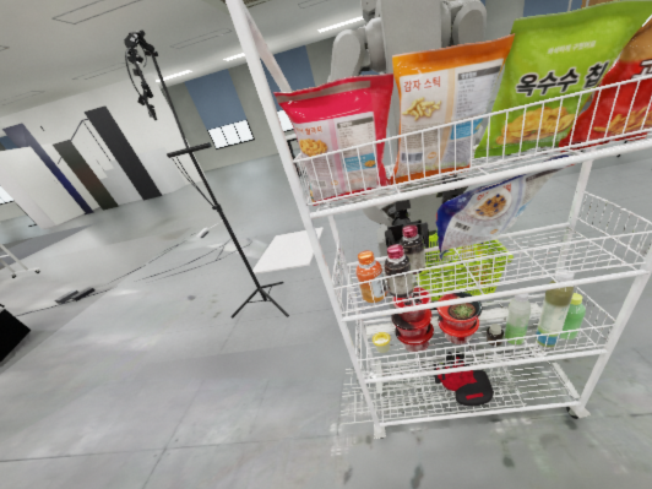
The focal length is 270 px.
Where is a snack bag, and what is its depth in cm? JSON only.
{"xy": [472, 218], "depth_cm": 56.2}
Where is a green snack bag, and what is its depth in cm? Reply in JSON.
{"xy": [602, 36], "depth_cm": 36.1}
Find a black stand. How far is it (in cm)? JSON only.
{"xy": [131, 52], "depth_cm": 111.3}
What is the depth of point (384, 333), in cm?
88.7
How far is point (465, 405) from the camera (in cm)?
92.6
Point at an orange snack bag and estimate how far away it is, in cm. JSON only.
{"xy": [476, 74], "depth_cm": 39.0}
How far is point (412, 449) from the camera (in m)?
0.97
